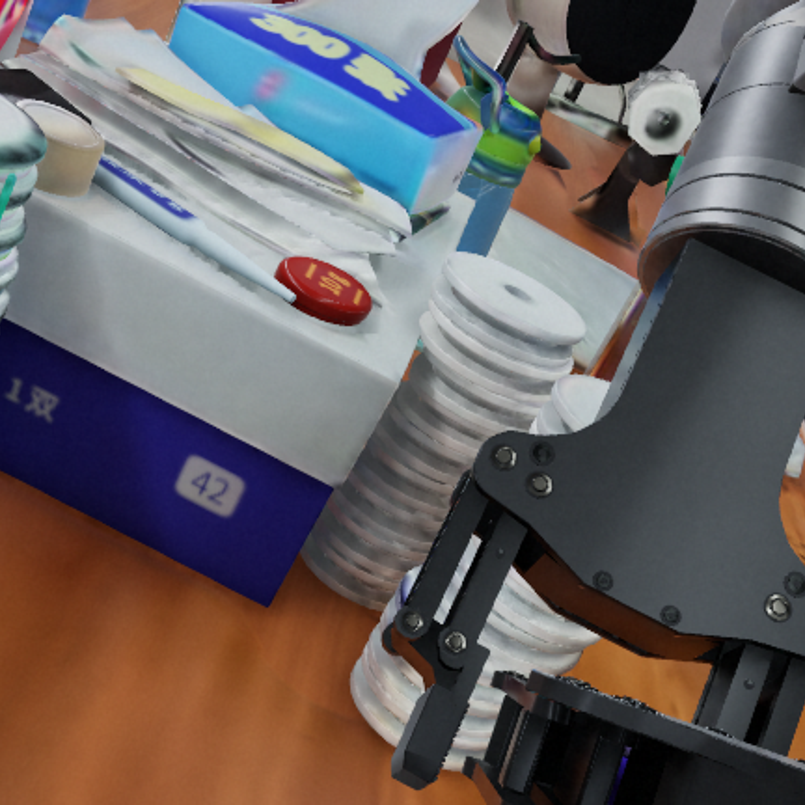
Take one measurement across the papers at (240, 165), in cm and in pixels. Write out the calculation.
True span: about 18.1 cm
Edges: (48, 30), (368, 256)
Apparent span = sqrt((368 - 48)^2 + (256 - 30)^2) = 392 px
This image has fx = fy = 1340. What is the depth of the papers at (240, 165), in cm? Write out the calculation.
Distance = focal length * true span / apparent span = 1340 * 18.1 / 392 = 61.9 cm
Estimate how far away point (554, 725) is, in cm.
22.3
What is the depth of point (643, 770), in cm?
19.5
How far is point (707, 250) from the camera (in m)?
0.333
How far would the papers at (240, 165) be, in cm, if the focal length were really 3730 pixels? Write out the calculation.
Distance = focal length * true span / apparent span = 3730 * 18.1 / 392 = 172.2 cm
